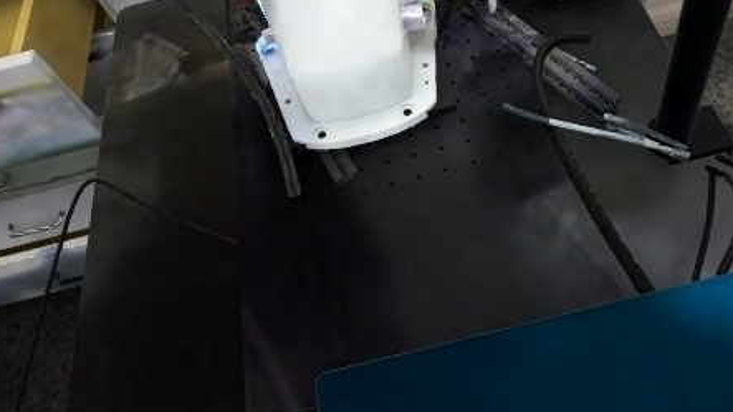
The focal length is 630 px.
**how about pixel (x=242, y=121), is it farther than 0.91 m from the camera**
nope

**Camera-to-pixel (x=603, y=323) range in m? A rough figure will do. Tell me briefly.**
Around 0.31 m.

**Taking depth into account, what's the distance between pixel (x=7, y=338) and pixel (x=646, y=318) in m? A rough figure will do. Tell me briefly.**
Somewhere around 1.60 m.

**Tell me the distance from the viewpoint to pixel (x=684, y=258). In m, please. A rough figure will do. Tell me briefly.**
It's 0.48 m away.

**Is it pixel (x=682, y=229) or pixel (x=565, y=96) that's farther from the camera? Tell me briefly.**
Pixel (x=565, y=96) is further away.

